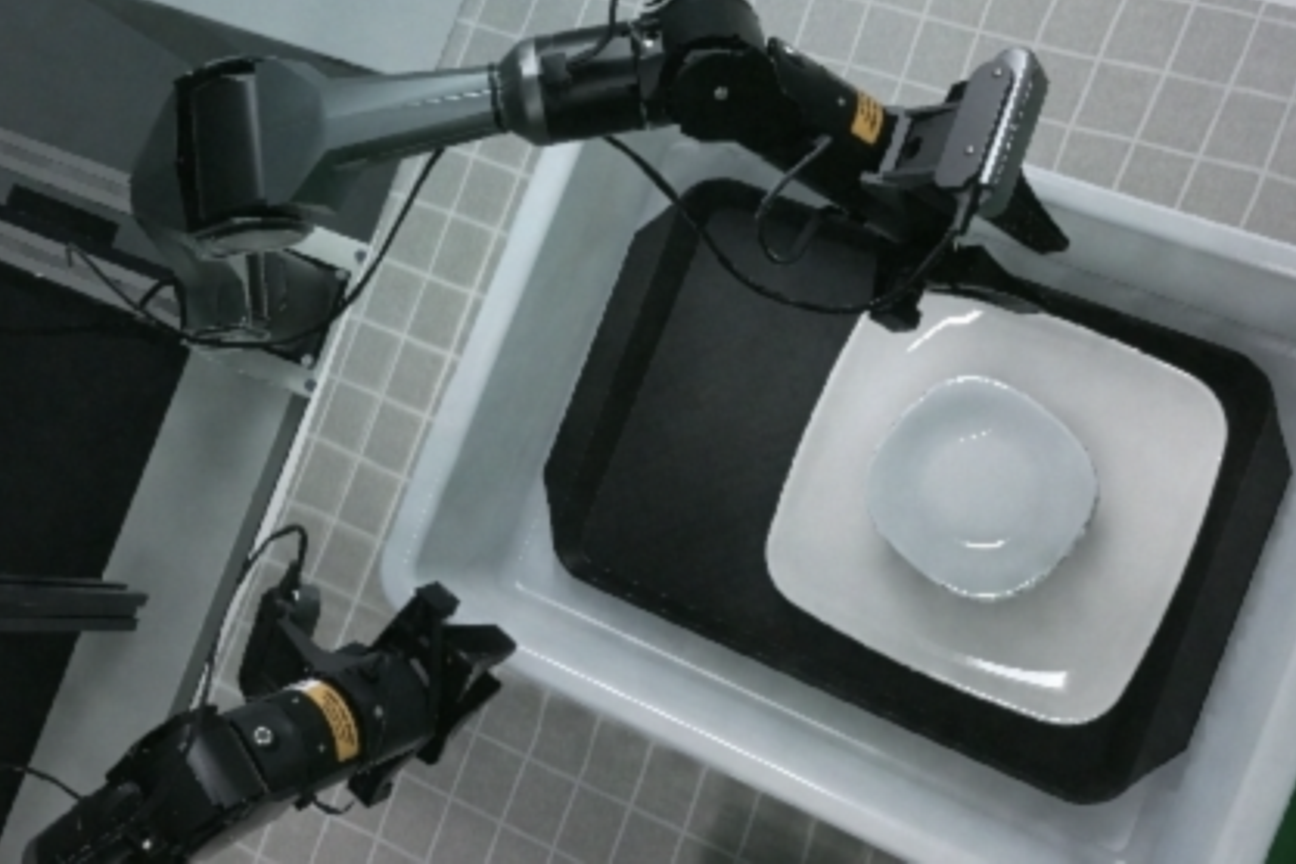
Input: Am I right that the small white dish at <949, 495> is wider than 10 cm? Return a boolean.
Output: True
Input: Estimate depth: the small white dish at <949, 495>.
Output: Roughly 114.7 cm
